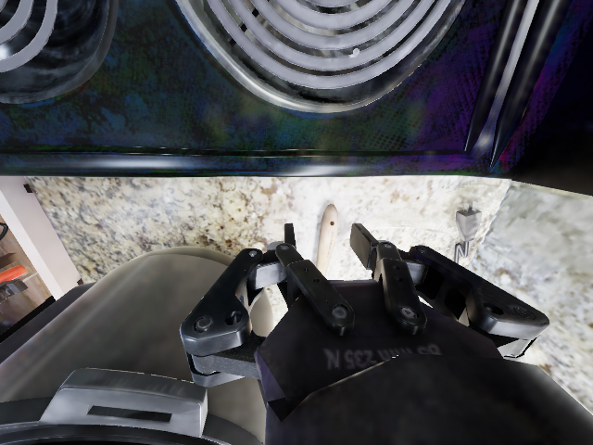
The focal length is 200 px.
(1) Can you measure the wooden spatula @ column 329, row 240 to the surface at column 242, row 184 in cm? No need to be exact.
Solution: 13
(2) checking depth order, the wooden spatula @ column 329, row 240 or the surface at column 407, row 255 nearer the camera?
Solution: surface at column 407, row 255
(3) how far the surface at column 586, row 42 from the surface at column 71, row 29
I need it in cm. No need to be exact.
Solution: 40
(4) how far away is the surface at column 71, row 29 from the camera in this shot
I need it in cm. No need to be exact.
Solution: 16
